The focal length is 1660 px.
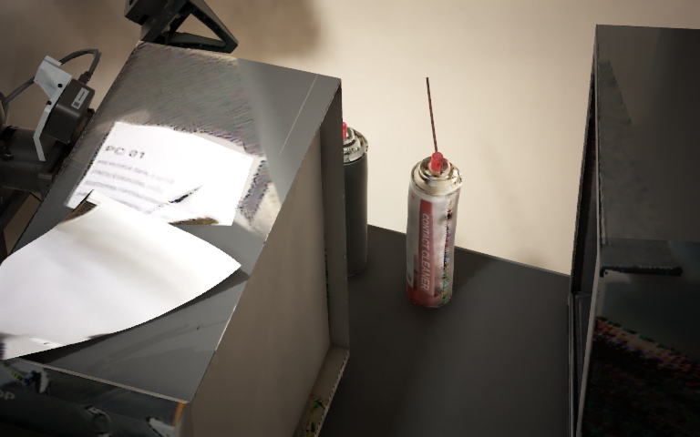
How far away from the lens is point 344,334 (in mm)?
1556

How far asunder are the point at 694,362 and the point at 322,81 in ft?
1.20

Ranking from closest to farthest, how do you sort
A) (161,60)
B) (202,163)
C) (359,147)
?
(202,163) < (161,60) < (359,147)

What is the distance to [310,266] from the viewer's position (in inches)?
56.64

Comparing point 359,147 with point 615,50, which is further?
point 359,147

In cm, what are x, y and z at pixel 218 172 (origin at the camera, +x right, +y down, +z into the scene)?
(-10.0, -3.5, 125.3)

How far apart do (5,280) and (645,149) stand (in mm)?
501

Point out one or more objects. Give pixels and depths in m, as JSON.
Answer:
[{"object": "white paper", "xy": [63, 269], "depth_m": 1.178}]

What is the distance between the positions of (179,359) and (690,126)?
18.13 inches

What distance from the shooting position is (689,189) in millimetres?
1266

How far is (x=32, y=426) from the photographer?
3.640 feet

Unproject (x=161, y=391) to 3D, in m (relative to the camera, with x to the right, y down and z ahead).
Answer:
(-0.126, 0.116, 1.115)

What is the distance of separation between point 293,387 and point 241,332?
0.703 ft

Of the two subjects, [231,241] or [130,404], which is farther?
[231,241]

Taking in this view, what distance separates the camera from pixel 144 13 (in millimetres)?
1506

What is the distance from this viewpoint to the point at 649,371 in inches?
50.63

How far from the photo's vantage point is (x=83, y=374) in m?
1.12

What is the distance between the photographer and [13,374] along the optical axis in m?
1.11
